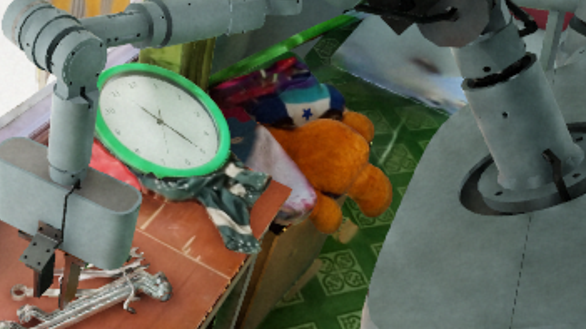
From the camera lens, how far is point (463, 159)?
0.455 metres

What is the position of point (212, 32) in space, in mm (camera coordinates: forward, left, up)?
(771, 89, 145)

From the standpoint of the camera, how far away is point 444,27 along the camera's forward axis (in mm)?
345

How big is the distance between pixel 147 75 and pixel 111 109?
0.134 meters

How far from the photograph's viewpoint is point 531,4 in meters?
0.732

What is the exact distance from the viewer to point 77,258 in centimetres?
71.6

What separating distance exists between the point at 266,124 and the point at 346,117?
0.257 m

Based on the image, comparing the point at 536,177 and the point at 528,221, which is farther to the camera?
the point at 536,177

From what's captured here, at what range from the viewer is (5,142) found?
693mm

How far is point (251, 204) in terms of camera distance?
1.226 m

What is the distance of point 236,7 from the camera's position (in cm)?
79.0

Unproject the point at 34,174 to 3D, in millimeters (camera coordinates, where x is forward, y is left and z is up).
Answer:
(668, 254, -10)

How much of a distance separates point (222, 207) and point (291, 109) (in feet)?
2.172

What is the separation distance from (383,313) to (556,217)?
94 mm

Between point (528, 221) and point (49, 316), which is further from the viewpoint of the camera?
point (49, 316)

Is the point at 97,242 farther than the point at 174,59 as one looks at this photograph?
No

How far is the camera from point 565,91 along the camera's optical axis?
470mm
